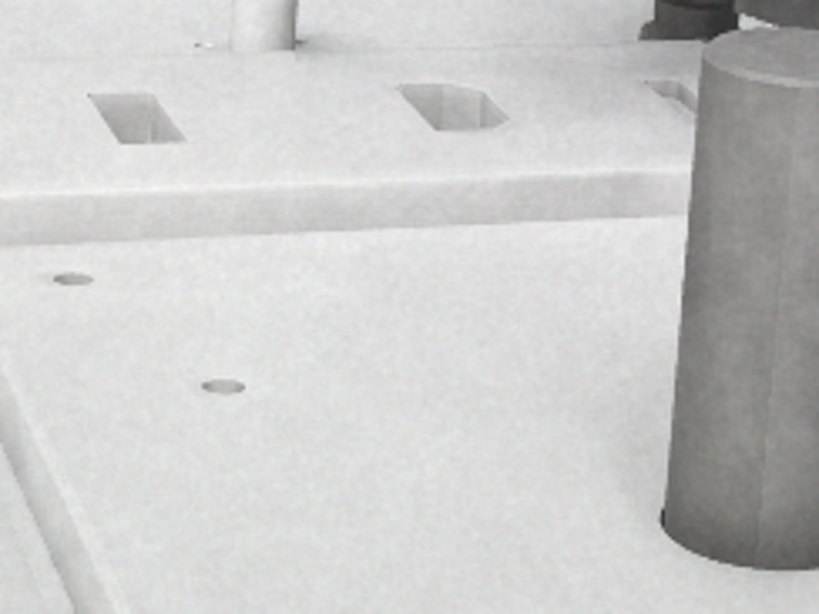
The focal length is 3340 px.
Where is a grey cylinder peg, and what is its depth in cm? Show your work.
Pixel: (790, 340)
Endpoints: (760, 570), (805, 30)
Apparent size = sqrt((805 - 760)**2 + (570 - 30)**2) = 542 px
Real size ~ 4.3 cm
Distance from the camera = focal length * real size / apparent size = 3340 * 4.3 / 542 = 26.5 cm
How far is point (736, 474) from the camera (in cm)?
26.5
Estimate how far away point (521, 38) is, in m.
0.445
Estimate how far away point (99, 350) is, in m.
0.302
